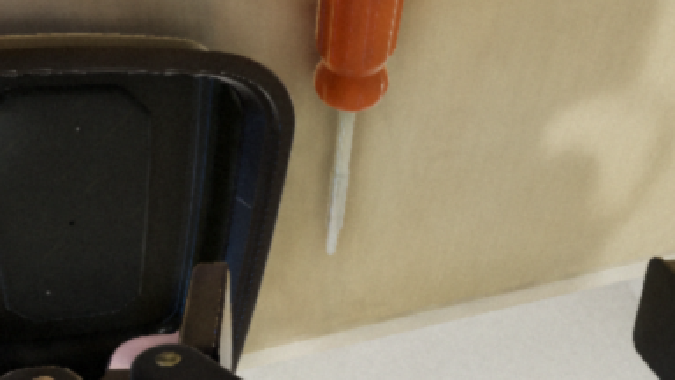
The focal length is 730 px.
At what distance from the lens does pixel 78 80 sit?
26.3cm

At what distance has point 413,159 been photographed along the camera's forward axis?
1.182ft

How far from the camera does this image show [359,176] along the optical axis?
0.356 meters

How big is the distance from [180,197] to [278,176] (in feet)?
0.233

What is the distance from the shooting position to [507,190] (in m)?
0.404

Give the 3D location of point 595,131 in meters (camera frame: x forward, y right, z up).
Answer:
(0.392, 0.128, 0.028)

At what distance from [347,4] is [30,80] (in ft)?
0.374

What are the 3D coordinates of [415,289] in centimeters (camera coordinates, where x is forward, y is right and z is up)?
(44.5, 4.6, -6.0)

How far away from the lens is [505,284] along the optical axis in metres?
0.475

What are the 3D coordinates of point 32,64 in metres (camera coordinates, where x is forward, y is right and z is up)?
(0.204, -0.087, 0.036)

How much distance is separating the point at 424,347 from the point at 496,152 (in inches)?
9.87

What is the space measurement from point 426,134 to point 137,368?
262 millimetres

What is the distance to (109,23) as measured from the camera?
0.255m

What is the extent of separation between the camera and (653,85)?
38.2 cm

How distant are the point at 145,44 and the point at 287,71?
0.215 ft

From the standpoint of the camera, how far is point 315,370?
0.555m

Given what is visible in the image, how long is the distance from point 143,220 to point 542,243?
248mm

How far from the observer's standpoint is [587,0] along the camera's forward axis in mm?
327
